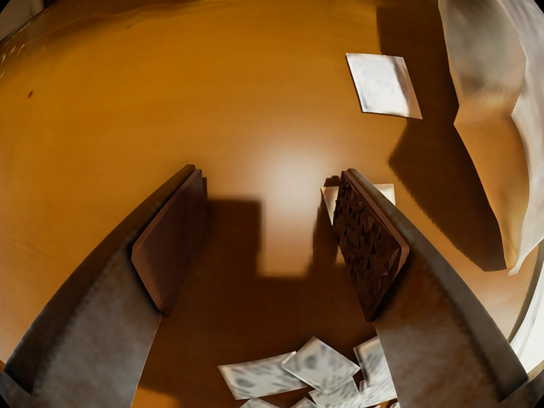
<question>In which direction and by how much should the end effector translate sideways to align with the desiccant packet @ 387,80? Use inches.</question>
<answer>right: 2.3 inches</answer>
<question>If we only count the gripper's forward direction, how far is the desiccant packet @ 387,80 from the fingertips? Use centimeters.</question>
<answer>approximately 3.4 centimeters</answer>
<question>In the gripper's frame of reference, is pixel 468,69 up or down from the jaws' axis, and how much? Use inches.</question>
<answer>up: 2.5 inches</answer>
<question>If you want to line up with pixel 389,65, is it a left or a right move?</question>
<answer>right</answer>
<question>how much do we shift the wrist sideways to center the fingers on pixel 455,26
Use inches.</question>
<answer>right: 3.3 inches</answer>
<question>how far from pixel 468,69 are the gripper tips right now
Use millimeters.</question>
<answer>approximately 112 millimeters</answer>
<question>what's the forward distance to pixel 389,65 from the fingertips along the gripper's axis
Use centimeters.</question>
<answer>approximately 4.0 centimeters</answer>
